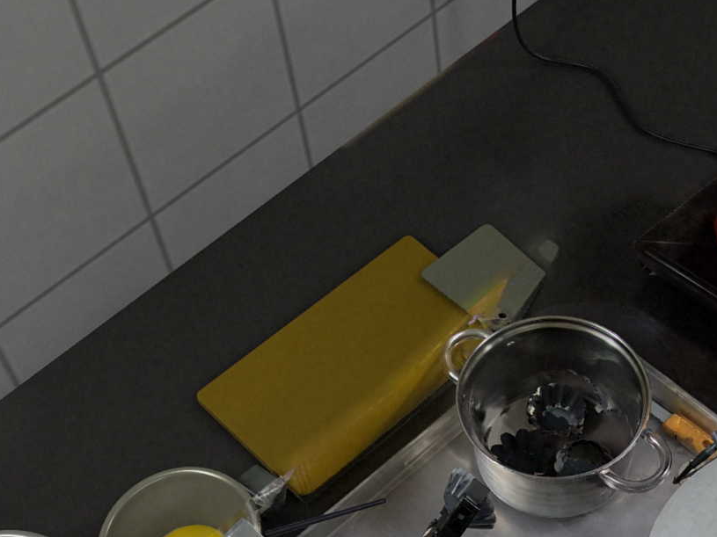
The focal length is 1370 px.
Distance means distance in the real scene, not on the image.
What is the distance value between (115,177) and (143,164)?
40mm

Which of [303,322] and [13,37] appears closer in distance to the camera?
[13,37]

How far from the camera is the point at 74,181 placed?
1547 mm

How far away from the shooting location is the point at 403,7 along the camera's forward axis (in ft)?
5.860

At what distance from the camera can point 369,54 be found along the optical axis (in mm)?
1791

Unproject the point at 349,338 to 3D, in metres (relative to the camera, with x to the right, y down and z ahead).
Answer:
(-0.011, 0.084, 1.637)

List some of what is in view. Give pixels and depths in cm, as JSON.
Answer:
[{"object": "scraper", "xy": [490, 260], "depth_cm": 169.1}, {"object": "yellow chopping board", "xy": [293, 398], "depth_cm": 159.4}, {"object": "small knife", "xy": [693, 438], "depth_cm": 149.9}, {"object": "flower mold", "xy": [558, 416], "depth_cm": 153.8}]

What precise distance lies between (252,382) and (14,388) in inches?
11.87

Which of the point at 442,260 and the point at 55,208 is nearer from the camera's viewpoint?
the point at 55,208

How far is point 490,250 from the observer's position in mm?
1702

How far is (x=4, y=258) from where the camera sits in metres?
1.538

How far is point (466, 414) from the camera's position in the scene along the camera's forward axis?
1.441 metres

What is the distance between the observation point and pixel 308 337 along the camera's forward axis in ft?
5.401

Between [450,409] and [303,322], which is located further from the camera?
[303,322]

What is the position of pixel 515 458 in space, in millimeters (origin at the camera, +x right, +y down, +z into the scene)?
(173, 210, 1519)

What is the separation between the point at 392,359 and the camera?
1611 mm

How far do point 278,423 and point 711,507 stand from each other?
873 mm

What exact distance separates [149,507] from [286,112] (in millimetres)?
538
